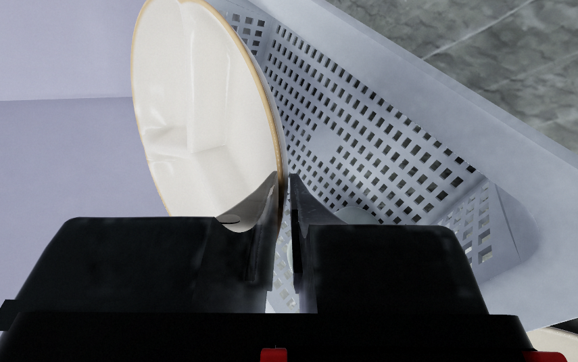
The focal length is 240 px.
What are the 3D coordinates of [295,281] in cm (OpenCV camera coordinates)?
(0.3, 3.6, 8.8)

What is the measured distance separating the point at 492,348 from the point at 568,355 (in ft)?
0.847

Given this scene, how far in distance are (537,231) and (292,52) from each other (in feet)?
0.894

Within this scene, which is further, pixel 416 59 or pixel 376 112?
pixel 376 112

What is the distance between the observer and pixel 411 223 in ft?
0.768

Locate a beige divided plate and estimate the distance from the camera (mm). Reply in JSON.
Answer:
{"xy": [230, 114], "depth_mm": 182}

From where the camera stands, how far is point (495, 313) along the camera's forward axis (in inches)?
3.95

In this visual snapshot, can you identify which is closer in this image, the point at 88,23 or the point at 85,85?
the point at 88,23

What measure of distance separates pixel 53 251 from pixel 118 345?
0.016 m

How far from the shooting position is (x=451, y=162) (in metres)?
0.195

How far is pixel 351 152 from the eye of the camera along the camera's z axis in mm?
259

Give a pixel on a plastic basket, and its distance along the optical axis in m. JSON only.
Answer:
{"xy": [534, 266], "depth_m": 0.087}

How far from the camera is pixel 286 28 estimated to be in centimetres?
27.4

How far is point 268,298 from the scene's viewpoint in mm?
263

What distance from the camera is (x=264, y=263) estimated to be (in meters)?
0.084

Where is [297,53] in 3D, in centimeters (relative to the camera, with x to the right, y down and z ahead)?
(1.1, -14.6, 27.2)

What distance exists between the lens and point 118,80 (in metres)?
0.553

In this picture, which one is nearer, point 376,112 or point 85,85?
point 376,112

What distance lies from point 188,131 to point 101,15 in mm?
454
